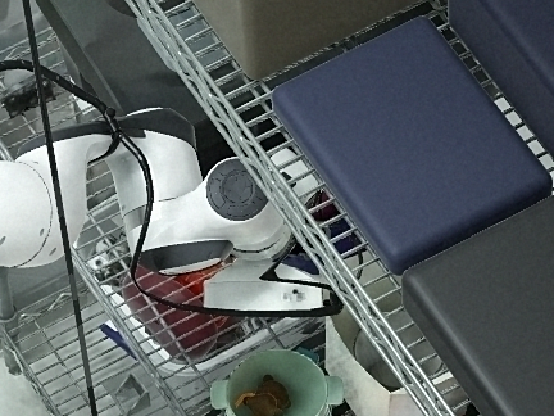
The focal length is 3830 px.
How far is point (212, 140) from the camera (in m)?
4.450
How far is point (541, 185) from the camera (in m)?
3.619
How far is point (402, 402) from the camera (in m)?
4.416
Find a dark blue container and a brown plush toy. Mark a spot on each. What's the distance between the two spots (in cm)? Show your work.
Dark blue container: at (378, 121), depth ~ 367.2 cm
Brown plush toy: at (271, 403), depth ~ 447.9 cm
Difference in the image plane ~ 30.3 cm
Depth difference = 447.9 - 367.2 = 80.7 cm
Distance = sqrt(difference in the image plane**2 + depth difference**2) = sqrt(30.3**2 + 80.7**2) = 86.2 cm
